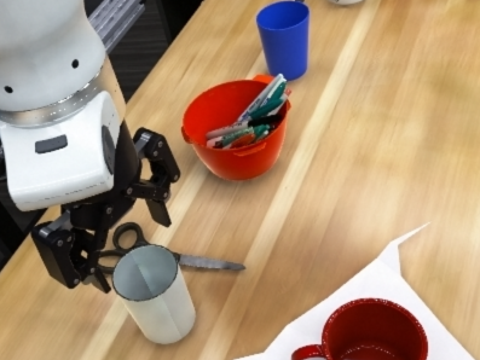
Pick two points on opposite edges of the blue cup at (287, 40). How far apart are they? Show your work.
Real span ≈ 6.9 cm
Opposite edges: (261, 40), (308, 40)
Span in the image = 308 − 261 = 47 px
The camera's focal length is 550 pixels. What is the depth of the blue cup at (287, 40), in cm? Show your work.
Distance from the camera = focal length × real span ÷ span in the image = 550 × 6.9 ÷ 47 = 80.7 cm
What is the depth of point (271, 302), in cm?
62.0
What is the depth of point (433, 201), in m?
0.659
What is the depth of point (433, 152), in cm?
70.6
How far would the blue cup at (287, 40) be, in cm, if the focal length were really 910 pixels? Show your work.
Distance from the camera = focal length × real span ÷ span in the image = 910 × 6.9 ÷ 47 = 133.6 cm
